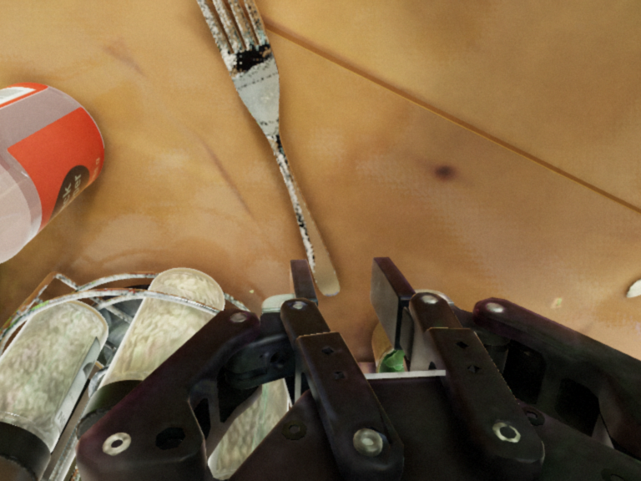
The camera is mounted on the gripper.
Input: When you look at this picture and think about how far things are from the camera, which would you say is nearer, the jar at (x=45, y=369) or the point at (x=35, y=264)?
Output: the jar at (x=45, y=369)
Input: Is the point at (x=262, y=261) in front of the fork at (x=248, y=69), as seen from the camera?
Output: no
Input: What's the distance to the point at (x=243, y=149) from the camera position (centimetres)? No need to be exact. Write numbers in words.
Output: twenty centimetres
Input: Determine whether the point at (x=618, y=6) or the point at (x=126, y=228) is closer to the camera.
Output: the point at (x=618, y=6)
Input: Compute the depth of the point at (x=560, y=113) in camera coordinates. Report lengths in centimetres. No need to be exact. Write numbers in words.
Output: twenty centimetres
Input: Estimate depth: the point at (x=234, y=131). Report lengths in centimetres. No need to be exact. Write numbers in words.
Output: nineteen centimetres
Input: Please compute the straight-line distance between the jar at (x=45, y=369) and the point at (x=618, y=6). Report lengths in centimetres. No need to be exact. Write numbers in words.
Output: thirty centimetres
